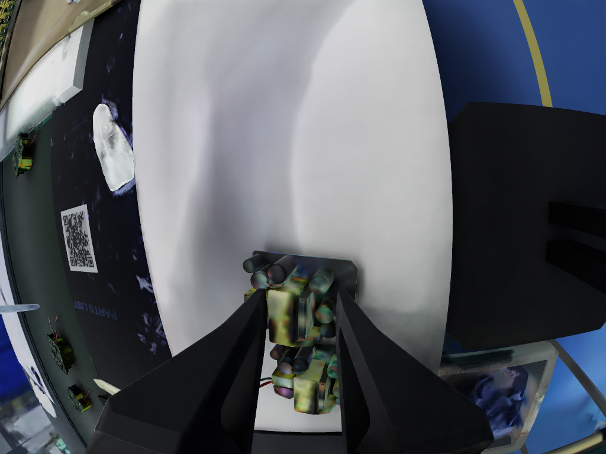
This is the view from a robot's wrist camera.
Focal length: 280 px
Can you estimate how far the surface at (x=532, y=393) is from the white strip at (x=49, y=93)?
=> approximately 1156 mm
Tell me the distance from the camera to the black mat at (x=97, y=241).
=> approximately 181 mm
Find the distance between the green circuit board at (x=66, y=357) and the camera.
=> approximately 229 mm
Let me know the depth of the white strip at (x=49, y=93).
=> approximately 166 mm
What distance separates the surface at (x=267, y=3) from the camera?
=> approximately 117 mm
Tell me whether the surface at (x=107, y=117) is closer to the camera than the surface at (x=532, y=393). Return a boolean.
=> true
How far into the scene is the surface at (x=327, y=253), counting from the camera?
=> approximately 128 mm
